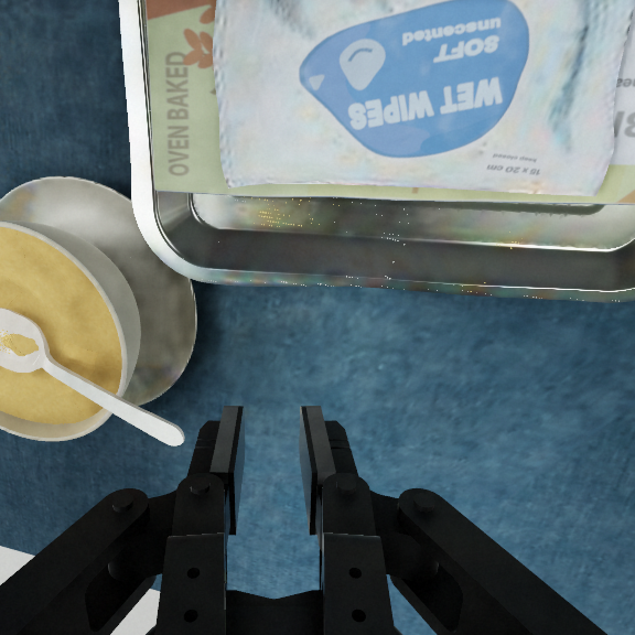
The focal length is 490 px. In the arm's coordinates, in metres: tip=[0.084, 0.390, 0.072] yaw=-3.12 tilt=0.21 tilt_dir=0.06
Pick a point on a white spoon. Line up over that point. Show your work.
White spoon: at (1, 322)
Going straight down, the gripper lands at: (315, 318)
Error right in the image ≈ -0.162 m
Error up in the image ≈ 0.000 m
Image right, in the arm's axes = (cos(yaw), sin(yaw)) = (cos(-3.12), sin(-3.12)) = (-1.000, -0.022)
Image up, in the arm's axes = (-sin(yaw), cos(yaw)) = (0.022, -1.000)
Move = error right × image right + error up × image up = -0.162 × (-1.000, -0.022) + 0.000 × (0.022, -1.000) = (0.162, 0.004) m
Target = tip + move = (0.084, 0.390) + (0.162, 0.004) = (0.246, 0.394) m
Distance to move = √(0.162² + 0.004²) = 0.162 m
Already lined up (within 0.02 m)? 0.162 ≥ 0.02, so no
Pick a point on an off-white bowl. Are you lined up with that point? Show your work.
Off-white bowl: at (108, 277)
Going straight down, the gripper lands at: (315, 318)
Error right in the image ≈ -0.093 m
Error up in the image ≈ 0.031 m
Image right, in the arm's axes = (cos(yaw), sin(yaw)) = (cos(-3.12), sin(-3.12)) = (-1.000, -0.022)
Image up, in the arm's axes = (-sin(yaw), cos(yaw)) = (0.022, -1.000)
Move = error right × image right + error up × image up = -0.093 × (-1.000, -0.022) + 0.031 × (0.022, -1.000) = (0.094, -0.029) m
Target = tip + move = (0.084, 0.390) + (0.094, -0.029) = (0.178, 0.361) m
Distance to move = √(0.094² + (-0.029)²) = 0.098 m
Lined up (within 0.02 m)? 0.098 ≥ 0.02, so no
